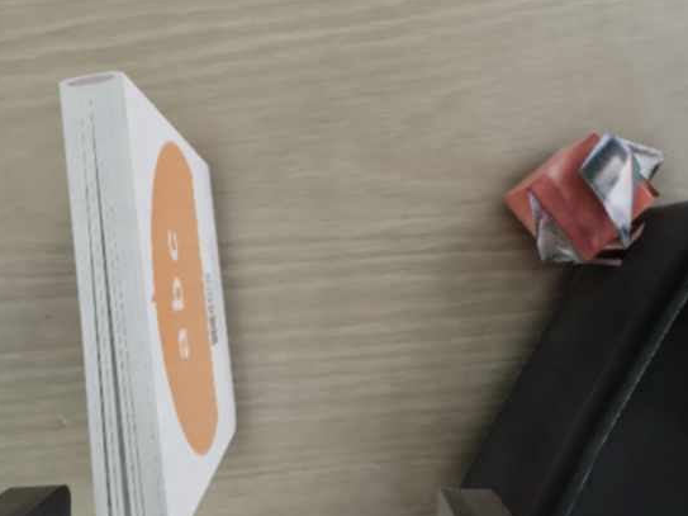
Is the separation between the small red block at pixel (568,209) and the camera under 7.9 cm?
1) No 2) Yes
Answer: 1)
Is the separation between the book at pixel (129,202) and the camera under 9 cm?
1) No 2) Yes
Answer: 1)
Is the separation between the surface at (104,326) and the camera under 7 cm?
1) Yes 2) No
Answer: 2)
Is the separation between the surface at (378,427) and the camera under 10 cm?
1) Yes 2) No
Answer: 2)
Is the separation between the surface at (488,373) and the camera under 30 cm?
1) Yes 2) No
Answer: 1)
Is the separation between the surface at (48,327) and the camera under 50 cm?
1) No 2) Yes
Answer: 2)
